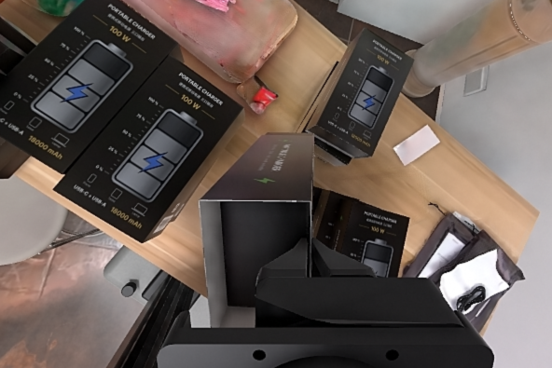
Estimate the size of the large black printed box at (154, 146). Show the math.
Physical size: about 18.0 cm
Endpoints: (100, 219), (205, 79)
Apparent size = sqrt((205 - 100)^2 + (219 - 79)^2) = 175 px
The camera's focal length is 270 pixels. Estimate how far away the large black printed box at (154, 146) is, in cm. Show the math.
Distance = focal length * physical size / apparent size = 270 * 18.0 / 175 = 27.8 cm
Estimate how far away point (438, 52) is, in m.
1.201
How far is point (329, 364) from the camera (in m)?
0.080
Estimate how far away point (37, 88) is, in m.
0.272
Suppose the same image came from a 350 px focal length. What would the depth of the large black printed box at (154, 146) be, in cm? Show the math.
Distance = focal length * physical size / apparent size = 350 * 18.0 / 175 = 36.0 cm
